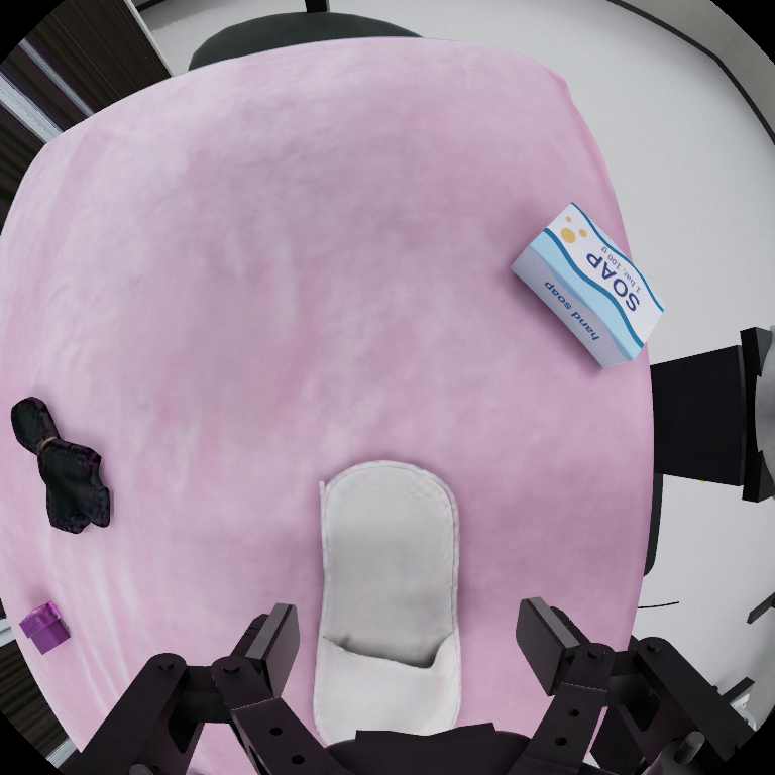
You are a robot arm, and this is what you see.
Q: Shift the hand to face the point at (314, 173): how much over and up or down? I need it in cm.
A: Left 6.3 centimetres / up 25.7 centimetres
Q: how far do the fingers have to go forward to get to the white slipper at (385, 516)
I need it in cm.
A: 8.0 centimetres
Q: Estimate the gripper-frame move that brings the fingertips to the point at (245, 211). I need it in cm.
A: Left 11.2 centimetres / up 22.6 centimetres / forward 8.9 centimetres
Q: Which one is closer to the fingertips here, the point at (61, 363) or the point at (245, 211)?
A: The point at (245, 211)
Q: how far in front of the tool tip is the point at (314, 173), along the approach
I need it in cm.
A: 9.0 centimetres
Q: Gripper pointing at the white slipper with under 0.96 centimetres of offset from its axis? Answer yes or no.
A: No
